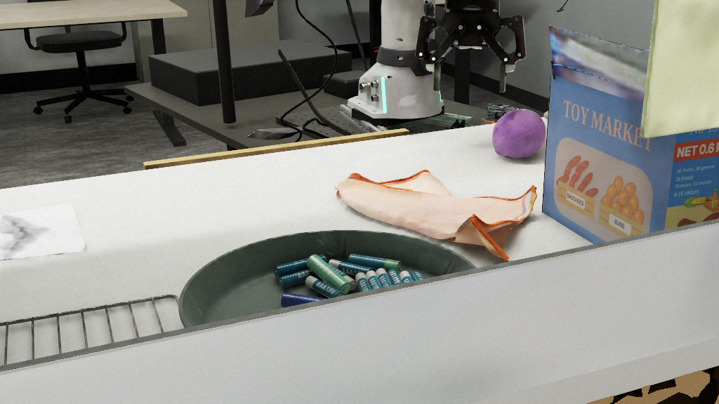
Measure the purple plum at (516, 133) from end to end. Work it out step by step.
Physical size ≈ 7.3 cm
Opposite edges: (492, 133), (545, 133)
Apparent size = 545 − 492 = 53 px
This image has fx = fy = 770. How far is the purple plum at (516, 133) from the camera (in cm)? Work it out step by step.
Depth = focal length × physical size / apparent size = 770 × 7.3 / 53 = 106.1 cm
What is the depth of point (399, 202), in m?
0.879
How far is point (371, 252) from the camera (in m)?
0.756
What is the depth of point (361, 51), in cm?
176.3
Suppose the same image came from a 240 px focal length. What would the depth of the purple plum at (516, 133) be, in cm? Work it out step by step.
Depth = focal length × physical size / apparent size = 240 × 7.3 / 53 = 33.1 cm
